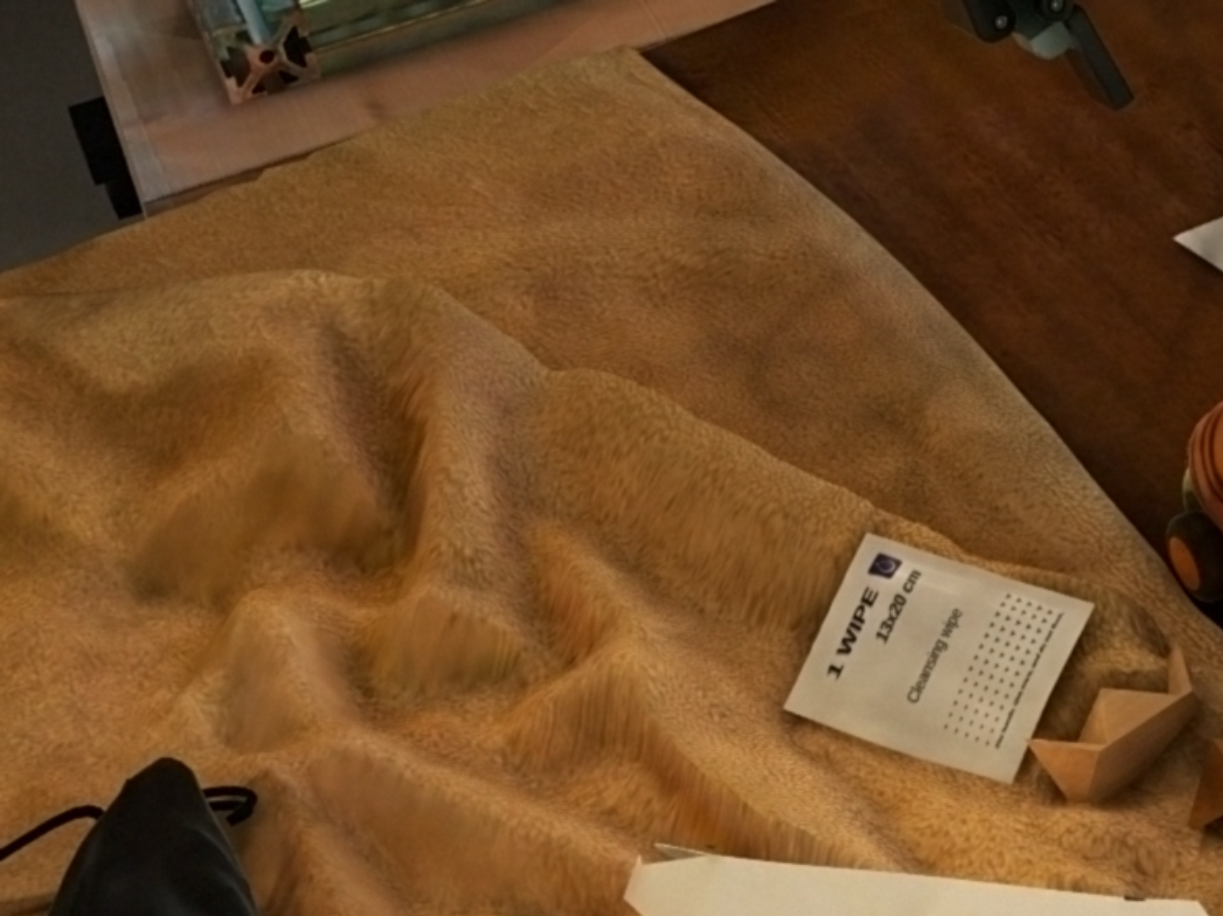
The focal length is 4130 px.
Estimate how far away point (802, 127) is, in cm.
153.9
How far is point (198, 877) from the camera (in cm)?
116.0
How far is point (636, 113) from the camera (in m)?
1.540
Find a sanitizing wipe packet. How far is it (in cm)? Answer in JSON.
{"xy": [921, 674], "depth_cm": 126.5}
